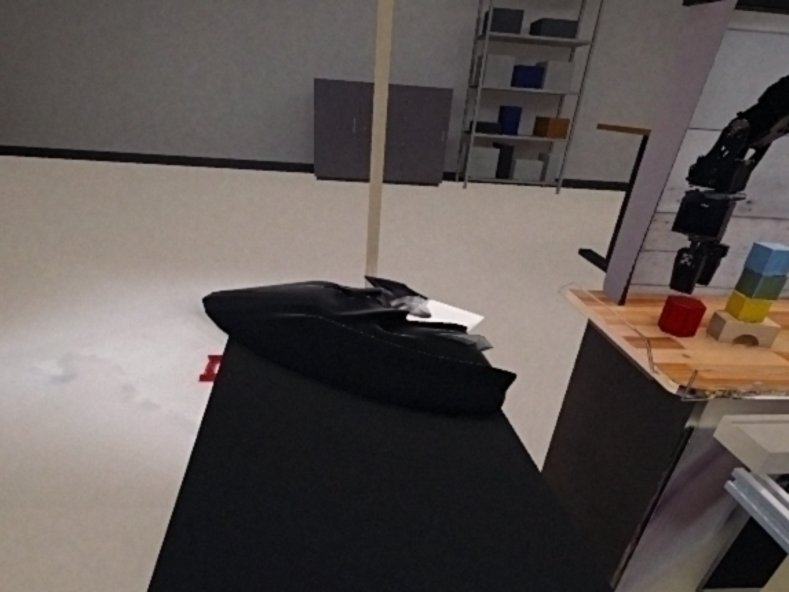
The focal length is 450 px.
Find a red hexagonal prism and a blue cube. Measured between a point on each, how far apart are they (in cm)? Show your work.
Red hexagonal prism: at (676, 320), depth ≈ 54.3 cm
Blue cube: at (762, 263), depth ≈ 50.3 cm
Gap in the image plane ≈ 9.4 cm
Depth gap = 54.3 − 50.3 = 4.0 cm
Distance = √(gap in the image plane² + depth gap²) = √(9.4² + 4.0²) = 10.2 cm
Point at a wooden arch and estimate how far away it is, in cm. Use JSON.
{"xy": [716, 326], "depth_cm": 54.8}
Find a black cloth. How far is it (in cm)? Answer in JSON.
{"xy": [405, 375], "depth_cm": 43.1}
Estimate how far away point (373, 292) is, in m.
0.588
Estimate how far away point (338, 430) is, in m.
0.391
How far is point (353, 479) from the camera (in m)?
0.341
